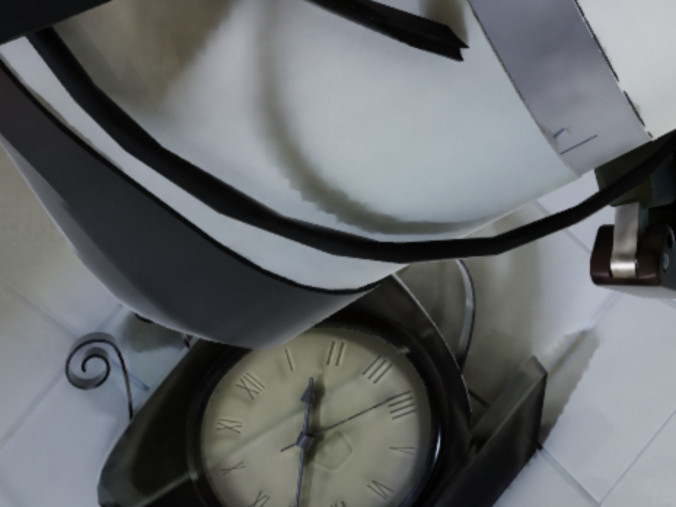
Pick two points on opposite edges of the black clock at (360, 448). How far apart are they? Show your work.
Physical size ≈ 24.5 cm
Edge pixels: (97, 501), (541, 412)
Size in pixels = √((541 − 97)² + (501 − 412)²) = 453 px
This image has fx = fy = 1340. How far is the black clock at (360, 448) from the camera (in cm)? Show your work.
Depth = focal length × physical size ÷ size in pixels = 1340 × 24.5 ÷ 453 = 72.5 cm
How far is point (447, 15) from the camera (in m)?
0.27
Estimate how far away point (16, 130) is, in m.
0.26
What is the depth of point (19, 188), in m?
0.72
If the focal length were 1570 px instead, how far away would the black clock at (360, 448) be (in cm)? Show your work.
Depth = focal length × physical size ÷ size in pixels = 1570 × 24.5 ÷ 453 = 84.9 cm
